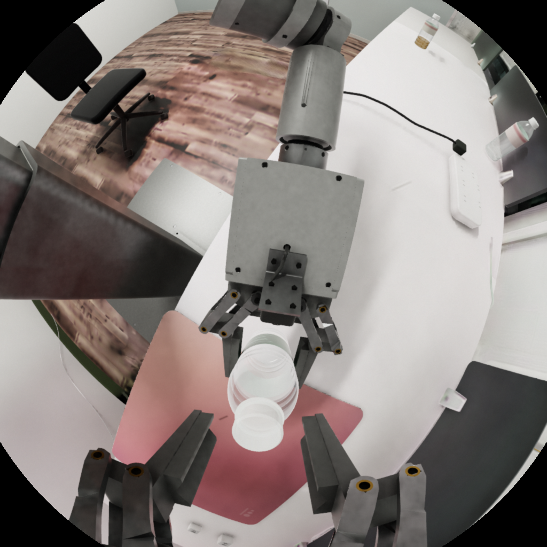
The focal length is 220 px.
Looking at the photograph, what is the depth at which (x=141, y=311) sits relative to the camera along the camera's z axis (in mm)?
652

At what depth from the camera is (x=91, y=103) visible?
2.410 feet

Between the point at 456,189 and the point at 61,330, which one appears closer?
the point at 456,189

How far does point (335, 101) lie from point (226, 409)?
16.81 inches

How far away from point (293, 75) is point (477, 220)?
48.2 centimetres

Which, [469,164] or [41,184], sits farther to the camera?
[469,164]

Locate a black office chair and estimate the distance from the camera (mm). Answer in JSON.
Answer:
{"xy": [117, 81], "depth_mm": 747}

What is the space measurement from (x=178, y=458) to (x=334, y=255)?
0.155m

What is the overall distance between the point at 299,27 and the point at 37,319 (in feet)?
6.451

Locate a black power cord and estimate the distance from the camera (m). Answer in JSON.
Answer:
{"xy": [456, 148], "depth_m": 0.331}

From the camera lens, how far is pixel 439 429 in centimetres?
28.7

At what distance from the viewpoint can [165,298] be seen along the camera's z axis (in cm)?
65.7

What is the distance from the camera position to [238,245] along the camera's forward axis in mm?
159

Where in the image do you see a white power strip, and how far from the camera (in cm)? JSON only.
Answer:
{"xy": [468, 190], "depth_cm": 33.3}

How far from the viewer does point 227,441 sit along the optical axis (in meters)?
0.316

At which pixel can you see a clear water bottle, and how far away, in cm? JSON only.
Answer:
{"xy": [491, 149], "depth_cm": 35.3}

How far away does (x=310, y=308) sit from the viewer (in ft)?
0.598

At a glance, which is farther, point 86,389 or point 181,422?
point 86,389

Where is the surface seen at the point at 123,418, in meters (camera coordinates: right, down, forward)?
(-0.312, 0.301, 0.314)

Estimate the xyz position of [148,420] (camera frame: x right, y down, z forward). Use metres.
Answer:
(-0.244, 0.286, 0.316)

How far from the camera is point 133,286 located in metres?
0.340
